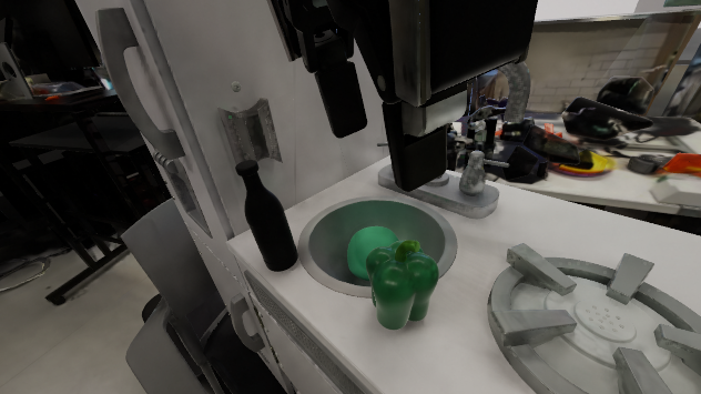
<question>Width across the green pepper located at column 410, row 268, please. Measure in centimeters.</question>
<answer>Approx. 4.5 cm</answer>
